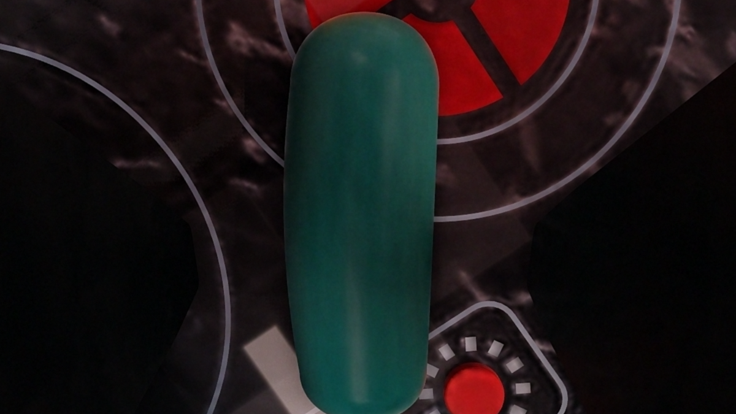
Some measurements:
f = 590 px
### Which one is farther, camera-wise: pixel [537, 202] or the green cucumber seen at [362, 150]? Reply in plain English.
Depth comparison of pixel [537, 202] and the green cucumber seen at [362, 150]: the farther is pixel [537, 202].

### Estimate the camera's range to pixel [344, 35]. [m] A rough figure will do. Reply in plain English.
Pixel [344, 35] lies at roughly 0.09 m from the camera.

### is the camera less than 0.2 m away from pixel [351, 84]
Yes or no?
yes

### Of pixel [495, 13] and pixel [409, 132], which one is farther from the camera? Reply in plain English.
As for pixel [409, 132] and pixel [495, 13], the farther away is pixel [495, 13].

